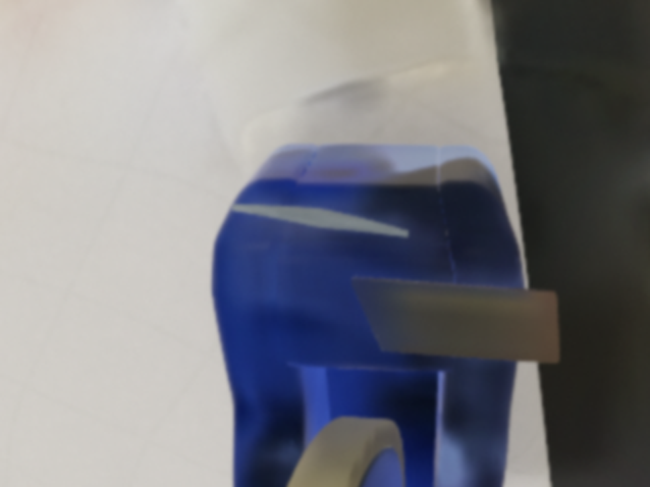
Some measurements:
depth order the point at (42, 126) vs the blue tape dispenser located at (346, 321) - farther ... The point at (42, 126).
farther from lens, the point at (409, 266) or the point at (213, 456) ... The point at (213, 456).
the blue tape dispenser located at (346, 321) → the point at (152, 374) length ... 10.3 centimetres.
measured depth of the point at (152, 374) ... 20.0 centimetres.
